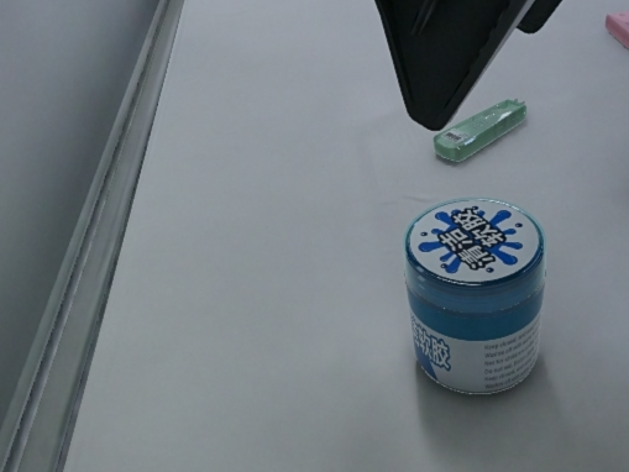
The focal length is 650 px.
1. Check: the spot at (268,220) nearer than 10 inches to camera?
no
2. How far does the camera sit from the translucent green case at (466,131) (inches)? No need to be exact. Reply in plain English.
19 inches, roughly.
3. Does the spot at (452,139) appear deeper in the image than the blue round jar at (493,350)?
yes
4. In this picture, how far from the camera is the spot at (83,218) (inches)? No need to be exact. Reply in plain English.
It's 21 inches away.
5. Give me the range from the camera to the spot at (368,389). (Unit: inches) No need to be exact. Reply in plain English.
It's about 13 inches away.
6. whether the spot at (218,307) is farther from the viewer than the spot at (336,64)
no
